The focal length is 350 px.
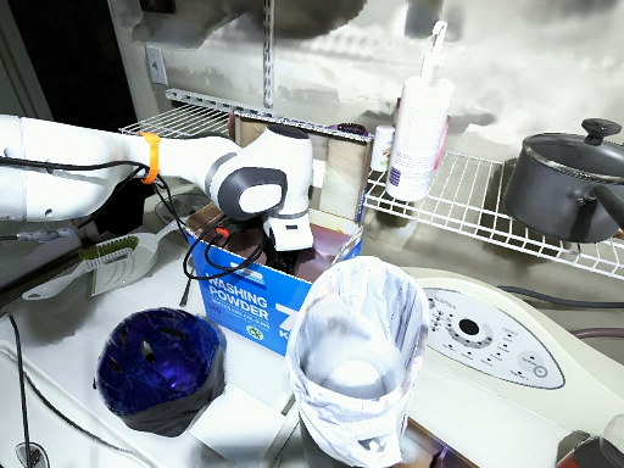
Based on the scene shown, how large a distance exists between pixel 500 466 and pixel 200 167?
0.694m

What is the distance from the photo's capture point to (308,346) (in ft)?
1.693

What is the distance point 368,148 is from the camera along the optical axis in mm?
570

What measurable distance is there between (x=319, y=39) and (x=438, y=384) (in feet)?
2.749

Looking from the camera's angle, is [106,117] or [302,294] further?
[106,117]

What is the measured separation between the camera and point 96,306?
0.831 meters

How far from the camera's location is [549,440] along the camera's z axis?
2.075 feet

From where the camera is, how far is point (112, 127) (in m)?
2.117

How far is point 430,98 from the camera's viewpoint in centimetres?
54.8

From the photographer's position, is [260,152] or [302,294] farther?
[302,294]

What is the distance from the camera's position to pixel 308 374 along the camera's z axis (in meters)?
0.532

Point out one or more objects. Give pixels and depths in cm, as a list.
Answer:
- gray pot (592, 206): 52.6 cm
- container (323, 360): 61.7 cm
- cookware (584, 157): 52.8 cm
- white rectangular sheet (239, 434): 61.8 cm
- tall white bottle (422, 148): 59.6 cm

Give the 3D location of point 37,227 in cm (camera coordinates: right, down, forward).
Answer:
(-145.4, -3.5, 187.3)

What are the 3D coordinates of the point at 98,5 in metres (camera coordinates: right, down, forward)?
(-1.110, -1.186, 1.837)

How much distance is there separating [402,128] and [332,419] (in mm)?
453

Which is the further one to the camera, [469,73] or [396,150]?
[469,73]

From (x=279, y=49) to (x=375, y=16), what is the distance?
27.1 centimetres

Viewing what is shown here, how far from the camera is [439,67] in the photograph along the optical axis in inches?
21.39
